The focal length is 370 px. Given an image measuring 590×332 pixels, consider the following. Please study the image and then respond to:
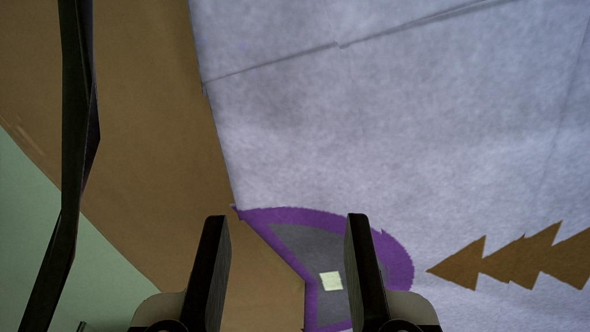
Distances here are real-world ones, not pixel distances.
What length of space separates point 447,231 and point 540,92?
0.085 m

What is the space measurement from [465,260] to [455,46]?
5.35 inches

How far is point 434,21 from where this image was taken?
11.7cm

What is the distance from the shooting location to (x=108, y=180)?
285mm

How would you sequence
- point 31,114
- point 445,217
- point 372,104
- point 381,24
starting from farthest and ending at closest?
point 31,114
point 445,217
point 372,104
point 381,24

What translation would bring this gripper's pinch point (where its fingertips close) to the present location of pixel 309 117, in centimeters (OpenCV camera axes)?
(0.8, -4.1, 1.8)

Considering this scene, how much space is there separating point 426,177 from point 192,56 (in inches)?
5.70

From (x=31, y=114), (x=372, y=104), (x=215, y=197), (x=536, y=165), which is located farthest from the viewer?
(x=215, y=197)

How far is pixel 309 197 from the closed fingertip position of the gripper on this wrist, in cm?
5.1

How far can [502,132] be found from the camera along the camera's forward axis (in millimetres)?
147

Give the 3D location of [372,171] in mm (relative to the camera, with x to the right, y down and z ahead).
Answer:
(35, 2, 165)

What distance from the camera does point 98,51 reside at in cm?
21.1

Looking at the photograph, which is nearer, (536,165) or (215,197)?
(536,165)

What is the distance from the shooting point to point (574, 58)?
12.6 centimetres

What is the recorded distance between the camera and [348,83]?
13.4 centimetres

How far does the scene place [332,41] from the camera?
4.84 inches

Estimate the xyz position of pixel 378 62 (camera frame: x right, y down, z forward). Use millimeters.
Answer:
(29, -36, 128)

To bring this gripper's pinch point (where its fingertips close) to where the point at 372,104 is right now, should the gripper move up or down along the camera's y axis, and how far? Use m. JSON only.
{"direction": "up", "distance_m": 0.045}

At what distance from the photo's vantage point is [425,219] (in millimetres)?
186

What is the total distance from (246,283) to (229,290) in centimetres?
2.7

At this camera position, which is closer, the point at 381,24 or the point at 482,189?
the point at 381,24

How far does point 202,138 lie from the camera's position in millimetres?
254

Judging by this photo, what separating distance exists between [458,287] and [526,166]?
0.105 m

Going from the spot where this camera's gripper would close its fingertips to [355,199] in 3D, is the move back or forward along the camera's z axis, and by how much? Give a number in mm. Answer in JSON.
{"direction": "forward", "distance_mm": 50}

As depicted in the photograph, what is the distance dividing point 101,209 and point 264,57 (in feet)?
0.819

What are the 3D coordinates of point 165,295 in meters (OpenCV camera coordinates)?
(-0.035, 0.035, 0.099)

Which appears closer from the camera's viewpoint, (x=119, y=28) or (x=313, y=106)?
(x=313, y=106)
